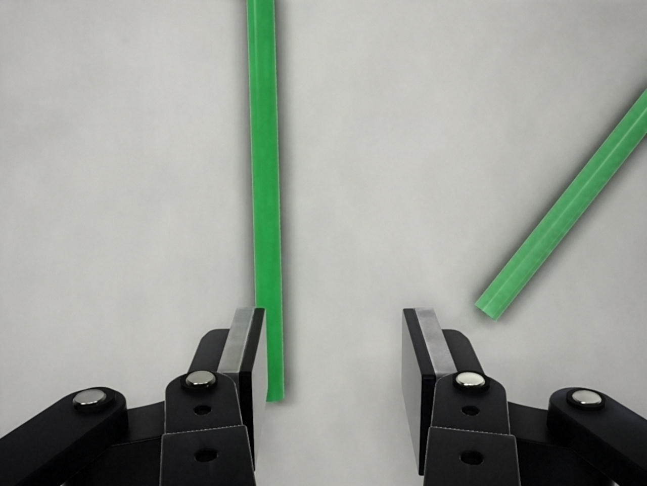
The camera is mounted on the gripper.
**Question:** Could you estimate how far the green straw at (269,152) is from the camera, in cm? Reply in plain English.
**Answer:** The camera is 20.9 centimeters from the green straw at (269,152).

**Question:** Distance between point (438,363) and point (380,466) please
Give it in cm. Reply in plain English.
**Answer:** Looks like 9.5 centimeters.

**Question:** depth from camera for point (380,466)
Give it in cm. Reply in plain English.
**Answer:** I'd say 22.4 centimeters.

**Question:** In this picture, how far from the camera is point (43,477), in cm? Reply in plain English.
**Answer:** Estimated at 10.6 centimeters.

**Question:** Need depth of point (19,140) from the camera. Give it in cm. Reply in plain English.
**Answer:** Looks like 21.4 centimeters.

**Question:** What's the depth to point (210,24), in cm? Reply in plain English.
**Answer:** Roughly 21.3 centimeters.

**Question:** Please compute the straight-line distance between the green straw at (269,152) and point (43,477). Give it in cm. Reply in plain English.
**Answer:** Around 12.2 centimeters, point to point.

